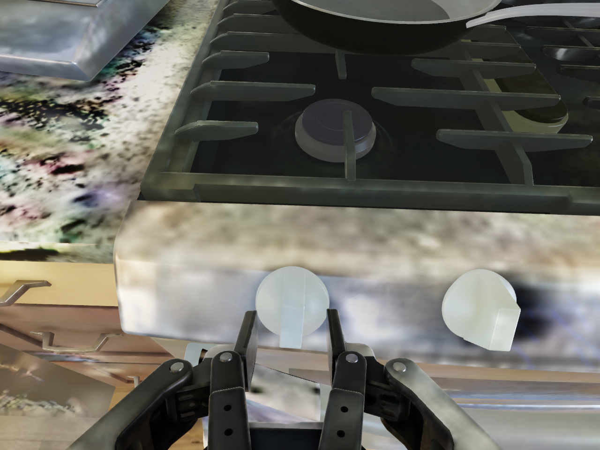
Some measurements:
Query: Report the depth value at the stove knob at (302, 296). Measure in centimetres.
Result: approx. 18.9 centimeters
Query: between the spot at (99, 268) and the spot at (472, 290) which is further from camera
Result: the spot at (99, 268)
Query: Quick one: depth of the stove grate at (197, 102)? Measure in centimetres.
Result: approx. 29.9 centimeters
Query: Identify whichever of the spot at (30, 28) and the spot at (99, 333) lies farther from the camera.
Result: the spot at (99, 333)
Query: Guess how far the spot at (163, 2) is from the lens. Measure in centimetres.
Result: approx. 43.5 centimeters
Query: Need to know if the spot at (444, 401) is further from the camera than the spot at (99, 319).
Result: no
